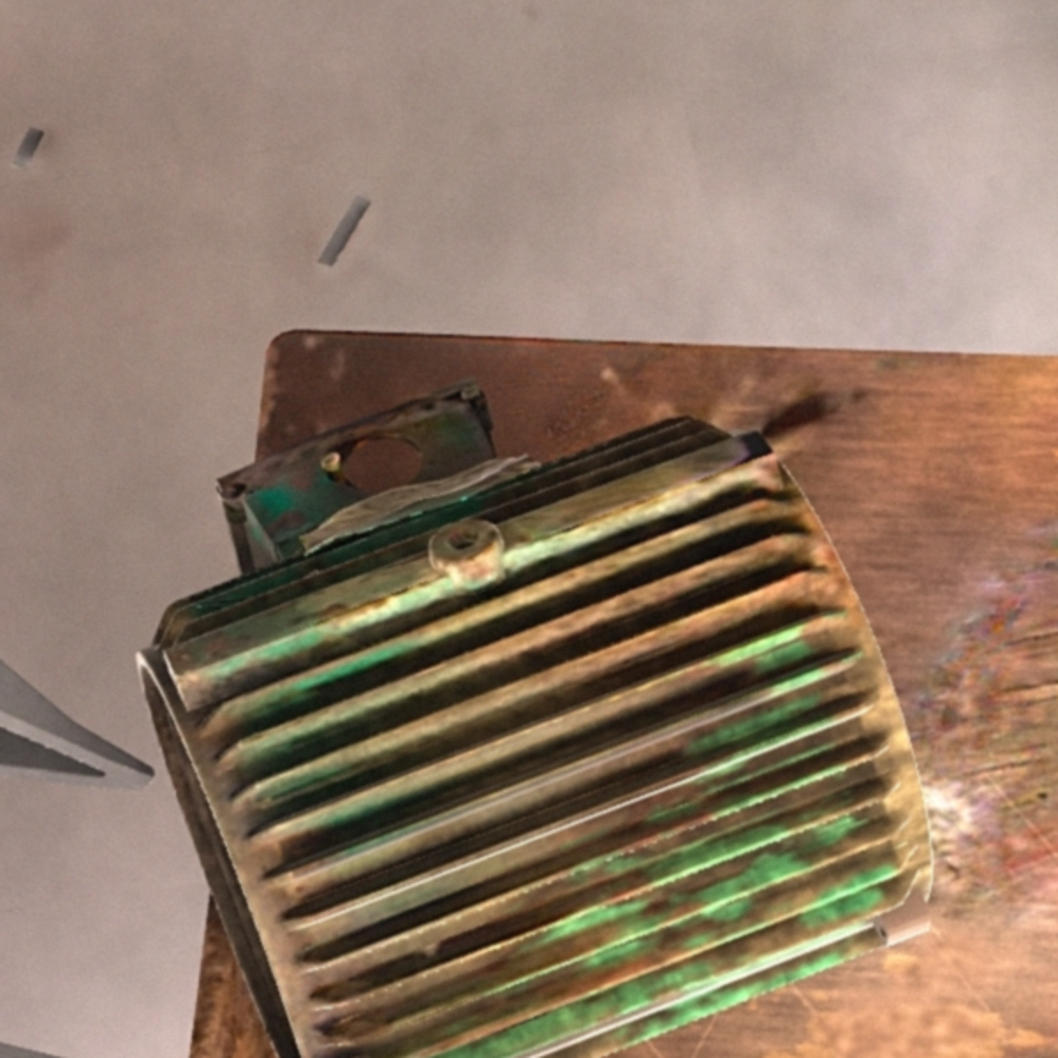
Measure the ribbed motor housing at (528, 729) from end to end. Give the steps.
Physical size ≈ 23.3 cm
Edges: (401, 405), (649, 1037)
Apparent size = √((649 - 401)² + (1037 - 405)²) = 679 px
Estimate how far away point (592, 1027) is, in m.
1.262
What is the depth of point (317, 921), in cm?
119.5
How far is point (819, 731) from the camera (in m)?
1.224
